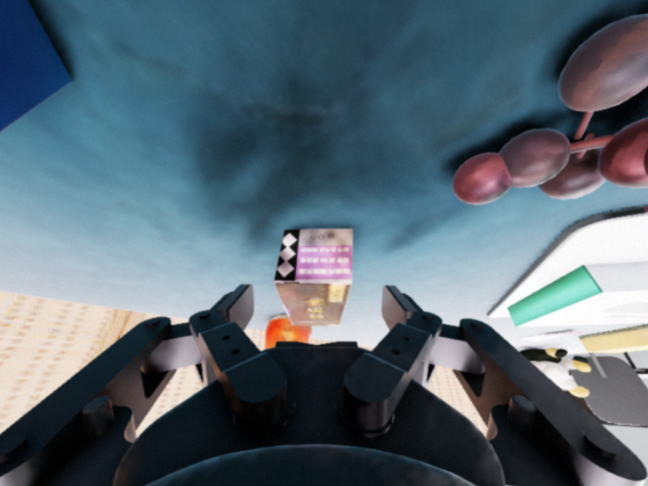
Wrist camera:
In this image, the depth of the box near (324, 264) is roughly 127 mm.
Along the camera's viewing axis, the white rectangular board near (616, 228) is 130 mm out.
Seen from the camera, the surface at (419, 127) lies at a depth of 86 mm.
